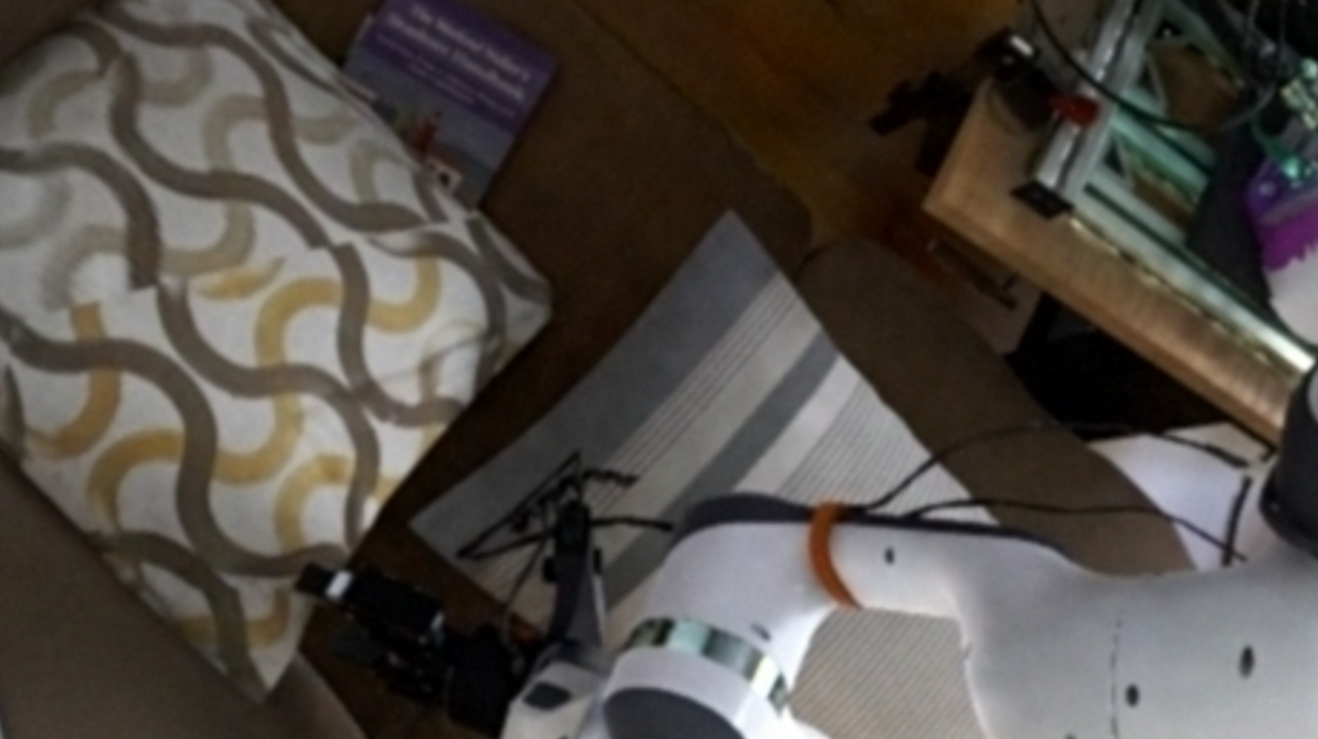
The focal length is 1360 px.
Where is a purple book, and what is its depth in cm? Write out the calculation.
Location: (471, 78)
Opposite edges: (352, 42), (515, 138)
Size in pixels = √((515 - 352)² + (138 - 42)²) = 189 px
Real size ≈ 16.3 cm
Depth = focal length × real size / size in pixels = 1360 × 16.3 / 189 = 117.3 cm
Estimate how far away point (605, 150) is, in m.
1.17
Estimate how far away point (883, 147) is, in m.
1.81
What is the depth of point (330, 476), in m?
0.90
